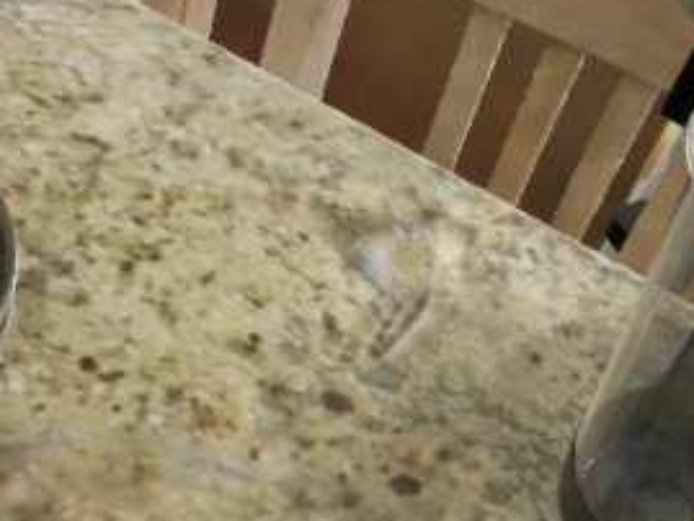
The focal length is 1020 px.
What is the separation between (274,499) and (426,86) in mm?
1190

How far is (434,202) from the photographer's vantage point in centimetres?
47.1

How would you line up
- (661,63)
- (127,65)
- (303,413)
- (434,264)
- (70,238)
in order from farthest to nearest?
(661,63) > (127,65) > (434,264) > (70,238) > (303,413)

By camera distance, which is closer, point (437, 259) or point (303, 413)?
point (303, 413)

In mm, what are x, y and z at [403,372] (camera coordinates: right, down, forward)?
(22, 44, 398)

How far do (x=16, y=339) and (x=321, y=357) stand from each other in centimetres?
11.3

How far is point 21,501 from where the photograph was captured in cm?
33.0

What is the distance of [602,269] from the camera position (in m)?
0.461

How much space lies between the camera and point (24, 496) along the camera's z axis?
0.331 meters

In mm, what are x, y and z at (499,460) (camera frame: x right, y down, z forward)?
(57, 74, 377)

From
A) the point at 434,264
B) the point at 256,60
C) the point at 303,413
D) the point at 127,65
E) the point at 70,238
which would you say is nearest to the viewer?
the point at 303,413

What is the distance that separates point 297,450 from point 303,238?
0.107 metres

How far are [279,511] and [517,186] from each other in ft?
1.110

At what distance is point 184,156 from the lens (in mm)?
460

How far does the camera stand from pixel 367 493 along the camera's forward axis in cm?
35.7

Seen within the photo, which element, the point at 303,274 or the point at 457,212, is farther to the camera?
the point at 457,212

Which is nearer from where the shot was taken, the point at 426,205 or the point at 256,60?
the point at 426,205

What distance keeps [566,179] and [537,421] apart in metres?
1.093

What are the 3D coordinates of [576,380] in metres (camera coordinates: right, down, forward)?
(0.093, 0.049, 0.412)

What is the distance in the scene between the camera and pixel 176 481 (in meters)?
0.346

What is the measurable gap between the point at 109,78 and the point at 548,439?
10.37 inches

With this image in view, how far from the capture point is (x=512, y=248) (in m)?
0.459

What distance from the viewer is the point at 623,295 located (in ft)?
1.483
